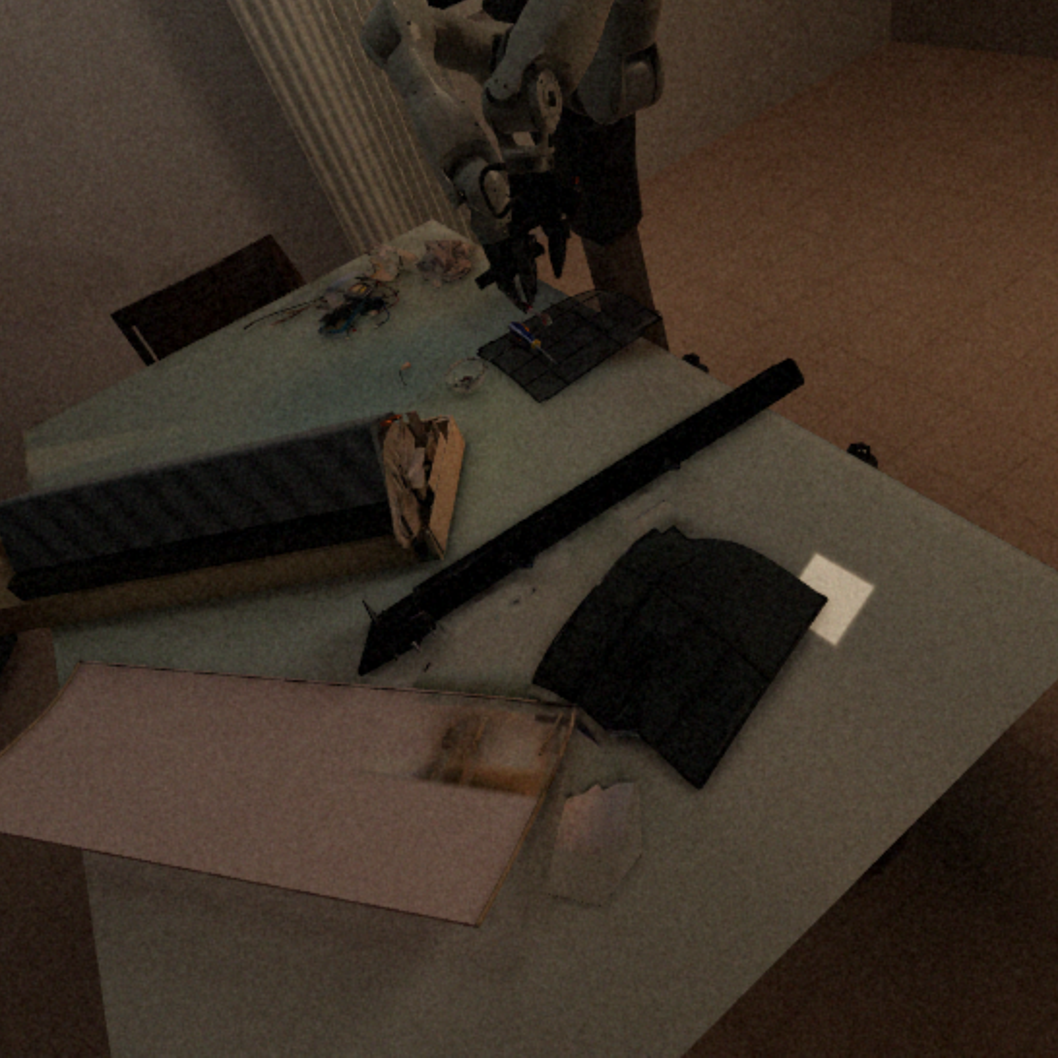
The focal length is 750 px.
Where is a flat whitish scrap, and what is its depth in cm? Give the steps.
Position in the image: (603, 861)
Opposite edges: (558, 831), (641, 850)
Size in pixels = sqrt((641 - 558)**2 + (850 - 831)**2) = 85 px
Actual size ~ 9.7 cm
Distance from the camera = focal length * actual size / size in pixels = 750 * 9.7 / 85 = 85.6 cm
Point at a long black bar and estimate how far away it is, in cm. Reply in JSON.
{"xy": [435, 591], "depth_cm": 109.9}
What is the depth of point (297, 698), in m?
1.062
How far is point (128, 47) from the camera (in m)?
2.424
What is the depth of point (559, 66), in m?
1.043
